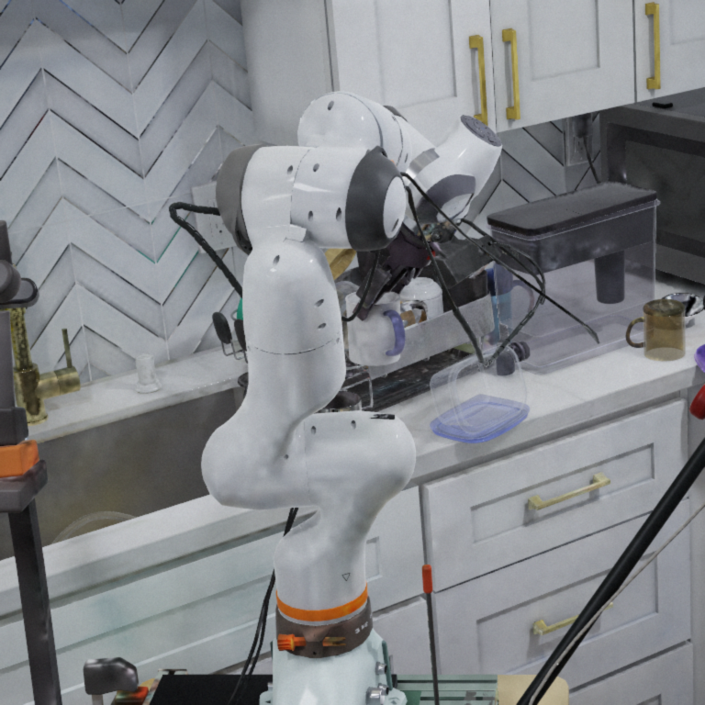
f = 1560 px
measured depth of the spot at pixel (37, 527)	1.68 metres
depth reading for the clear container seen at (456, 391)	2.33 metres
distance from camera to the drawer seen at (531, 490)	2.48 metres
the white cup seen at (384, 329) depth (from camera)	2.31 metres
the spot at pixel (124, 546) vs the spot at pixel (580, 9) closest	the spot at pixel (124, 546)
camera-to-blue lid seen at (486, 434) distance	2.36 metres
the spot at pixel (3, 529) distance from viewpoint	2.55 metres
